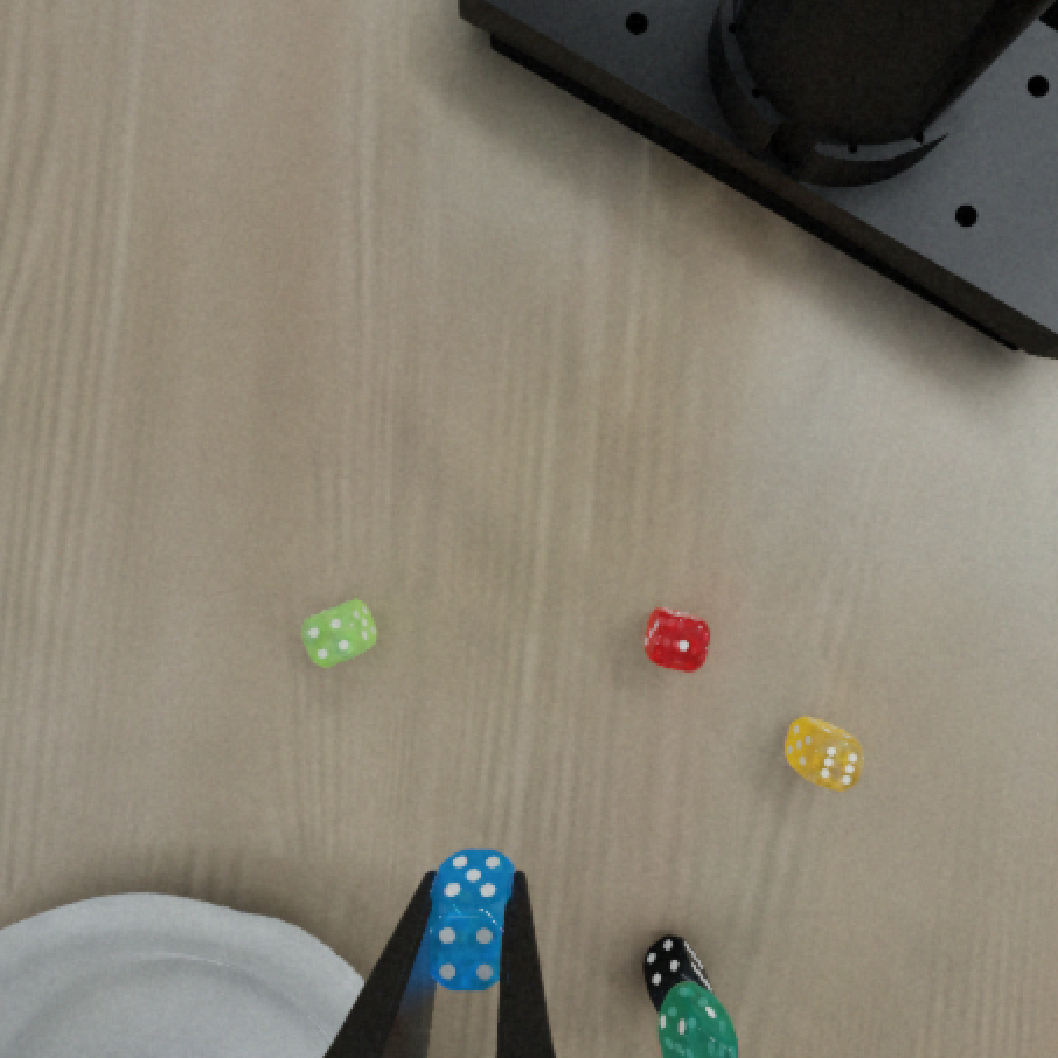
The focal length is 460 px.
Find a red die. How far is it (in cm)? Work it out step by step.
Location: (662, 638)
Endpoints: (645, 632), (707, 648)
Span in the image = √((707 − 645)² + (648 − 632)²) = 64 px
Real span ≈ 1.7 cm
Distance = focal length × real span ÷ span in the image = 460 × 1.7 ÷ 64 = 12.2 cm
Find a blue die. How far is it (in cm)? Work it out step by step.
Location: (463, 888)
Endpoints: (432, 914), (503, 924)
Span in the image = √((503 − 432)² + (924 − 914)²) = 72 px
Real span ≈ 1.2 cm
Distance = focal length × real span ÷ span in the image = 460 × 1.2 ÷ 72 = 7.7 cm
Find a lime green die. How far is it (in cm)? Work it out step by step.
Location: (337, 645)
Endpoints: (329, 608), (349, 658)
Span in the image = √((349 − 329)² + (658 − 608)²) = 54 px
Real span ≈ 1.4 cm
Distance = focal length × real span ÷ span in the image = 460 × 1.4 ÷ 54 = 11.9 cm
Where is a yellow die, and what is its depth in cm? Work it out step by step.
Location: (827, 755)
Endpoints: (810, 782), (838, 726)
Span in the image = √((838 − 810)² + (782 − 726)²) = 63 px
Real span ≈ 1.8 cm
Distance = focal length × real span ÷ span in the image = 460 × 1.8 ÷ 63 = 13.1 cm
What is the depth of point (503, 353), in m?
0.13
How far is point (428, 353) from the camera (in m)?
0.13
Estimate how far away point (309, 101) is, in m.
0.13
